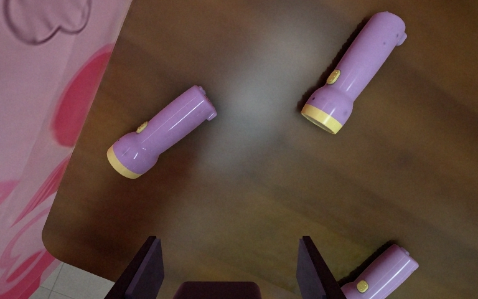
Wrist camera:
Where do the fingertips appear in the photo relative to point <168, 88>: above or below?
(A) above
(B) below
(B)
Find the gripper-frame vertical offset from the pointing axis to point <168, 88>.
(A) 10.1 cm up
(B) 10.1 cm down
(A)
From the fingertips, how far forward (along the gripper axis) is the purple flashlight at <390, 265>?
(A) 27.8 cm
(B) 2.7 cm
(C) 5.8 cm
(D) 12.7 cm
(D)
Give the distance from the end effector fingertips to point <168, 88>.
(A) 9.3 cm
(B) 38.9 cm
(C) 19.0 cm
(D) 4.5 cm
(C)
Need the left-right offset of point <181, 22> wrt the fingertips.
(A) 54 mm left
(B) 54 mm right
(A)
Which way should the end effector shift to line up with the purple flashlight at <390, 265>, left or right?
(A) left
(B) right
(B)
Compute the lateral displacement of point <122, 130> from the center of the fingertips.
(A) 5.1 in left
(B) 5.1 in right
(A)
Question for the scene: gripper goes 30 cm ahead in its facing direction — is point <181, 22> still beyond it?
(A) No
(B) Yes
(A)
